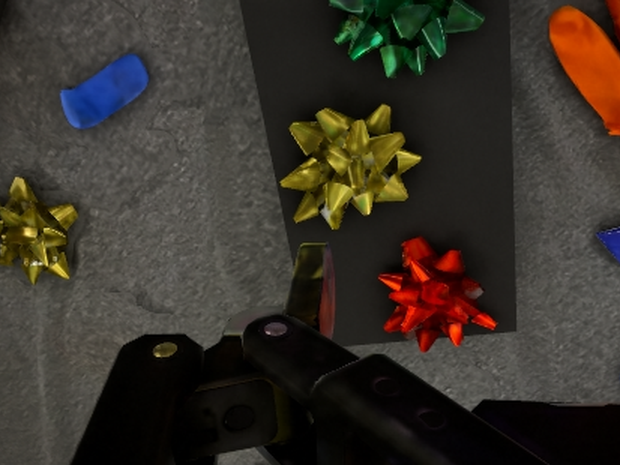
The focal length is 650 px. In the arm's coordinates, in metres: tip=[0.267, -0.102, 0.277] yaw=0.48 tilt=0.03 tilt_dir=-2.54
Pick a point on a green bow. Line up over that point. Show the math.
Green bow: pixel (416, 17)
Going straight down, the gripper lands at: (448, 99)
Error right in the picture ≈ -0.019 m
Error up in the picture ≈ 0.041 m
Picture right, in the arm's axes = (cos(yaw), sin(yaw)) = (cos(0.48), sin(0.48)) = (0.887, 0.462)
Picture up, in the arm's axes = (-sin(yaw), cos(yaw)) = (-0.462, 0.887)
Move = error right × picture right + error up × picture up = -0.019 × (0.887, 0.462) + 0.041 × (-0.462, 0.887) = (-0.036, 0.028) m
Target = tip + move = (0.267, -0.102) + (-0.036, 0.028) = (0.231, -0.074) m
Length of the move = √((-0.036)² + 0.028²) = 0.046 m
Already lined up (within 0.02 m)? 0.046 ≥ 0.02, so no
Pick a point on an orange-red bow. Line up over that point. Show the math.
Orange-red bow: pixel (443, 302)
Going straight down, the gripper lands at: (448, 99)
Error right in the picture ≈ 0.002 m
Error up in the picture ≈ -0.109 m
Picture right, in the arm's axes = (cos(yaw), sin(yaw)) = (cos(0.48), sin(0.48)) = (0.887, 0.462)
Picture up, in the arm's axes = (-sin(yaw), cos(yaw)) = (-0.462, 0.887)
Move = error right × picture right + error up × picture up = 0.002 × (0.887, 0.462) + (-0.109) × (-0.462, 0.887) = (0.052, -0.096) m
Target = tip + move = (0.267, -0.102) + (0.052, -0.096) = (0.319, -0.198) m
Length of the move = √(0.052² + (-0.096)²) = 0.109 m
Already lined up (within 0.02 m)? 0.109 ≥ 0.02, so no
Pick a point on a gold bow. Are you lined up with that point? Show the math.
Gold bow: pixel (23, 213)
Going straight down, the gripper lands at: (448, 99)
Error right in the picture ≈ -0.268 m
Error up in the picture ≈ -0.079 m
Picture right, in the arm's axes = (cos(yaw), sin(yaw)) = (cos(0.48), sin(0.48)) = (0.887, 0.462)
Picture up, in the arm's axes = (-sin(yaw), cos(yaw)) = (-0.462, 0.887)
Move = error right × picture right + error up × picture up = -0.268 × (0.887, 0.462) + (-0.079) × (-0.462, 0.887) = (-0.201, -0.194) m
Target = tip + move = (0.267, -0.102) + (-0.201, -0.194) = (0.066, -0.296) m
Length of the move = √((-0.201)² + (-0.194)²) = 0.279 m
Lined up (within 0.02 m)? 0.279 ≥ 0.02, so no
